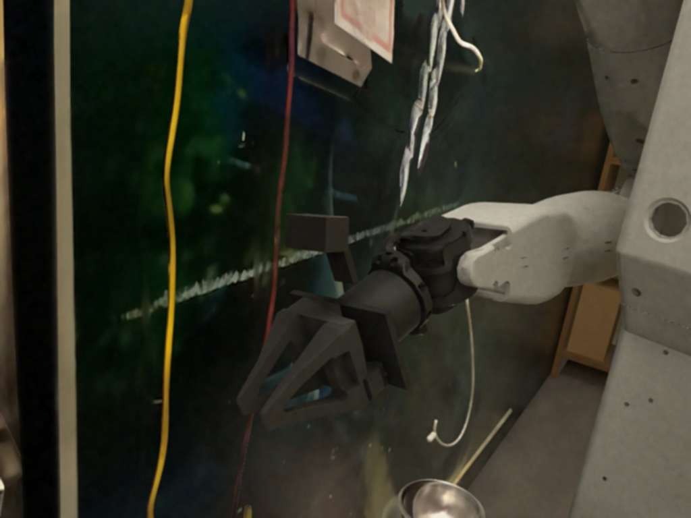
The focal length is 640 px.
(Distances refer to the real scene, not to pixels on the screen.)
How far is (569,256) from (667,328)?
139 mm

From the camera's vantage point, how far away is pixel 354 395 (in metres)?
0.453

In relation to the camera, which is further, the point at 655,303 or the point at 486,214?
the point at 486,214

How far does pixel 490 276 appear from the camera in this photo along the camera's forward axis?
0.539 meters

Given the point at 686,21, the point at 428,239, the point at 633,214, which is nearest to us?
the point at 686,21

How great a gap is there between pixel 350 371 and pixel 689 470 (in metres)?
0.303

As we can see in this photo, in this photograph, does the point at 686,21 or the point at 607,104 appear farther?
the point at 607,104

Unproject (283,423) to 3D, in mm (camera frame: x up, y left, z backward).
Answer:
(-111, 42, -429)

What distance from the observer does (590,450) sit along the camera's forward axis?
58.7 centimetres

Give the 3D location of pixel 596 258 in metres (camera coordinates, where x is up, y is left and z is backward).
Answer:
(0.000, -0.259, -0.661)

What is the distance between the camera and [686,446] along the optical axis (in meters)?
0.524

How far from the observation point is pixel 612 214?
26.98 inches

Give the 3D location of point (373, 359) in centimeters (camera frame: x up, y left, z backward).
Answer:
(-7.4, -2.1, -47.5)

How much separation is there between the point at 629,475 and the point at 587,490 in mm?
46

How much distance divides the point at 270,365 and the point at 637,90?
498 mm

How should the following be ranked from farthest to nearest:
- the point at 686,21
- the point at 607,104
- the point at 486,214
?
the point at 607,104 > the point at 486,214 > the point at 686,21

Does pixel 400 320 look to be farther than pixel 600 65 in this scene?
No

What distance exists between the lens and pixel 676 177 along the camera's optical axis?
0.451 m

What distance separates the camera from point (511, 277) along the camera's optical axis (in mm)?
560

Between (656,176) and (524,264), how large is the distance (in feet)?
0.473

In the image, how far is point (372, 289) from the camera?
19.35 inches

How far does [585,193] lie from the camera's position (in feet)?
2.334
